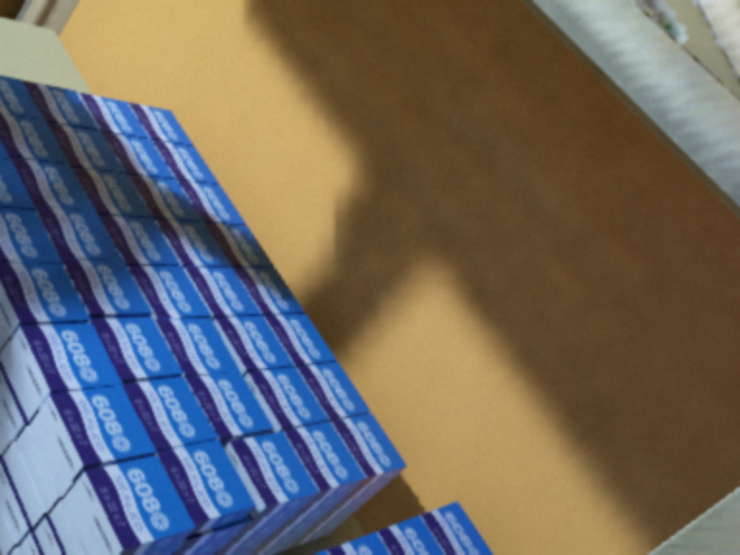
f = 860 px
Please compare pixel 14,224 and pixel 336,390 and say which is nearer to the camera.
Pixel 14,224.
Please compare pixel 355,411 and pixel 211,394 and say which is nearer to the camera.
Pixel 211,394.
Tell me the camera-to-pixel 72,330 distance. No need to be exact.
Around 0.50 meters.
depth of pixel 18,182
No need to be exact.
Around 0.56 meters.
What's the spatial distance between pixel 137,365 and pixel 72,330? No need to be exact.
Around 0.04 meters.
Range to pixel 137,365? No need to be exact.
Around 0.51 meters.
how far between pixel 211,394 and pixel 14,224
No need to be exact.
Around 0.16 meters.
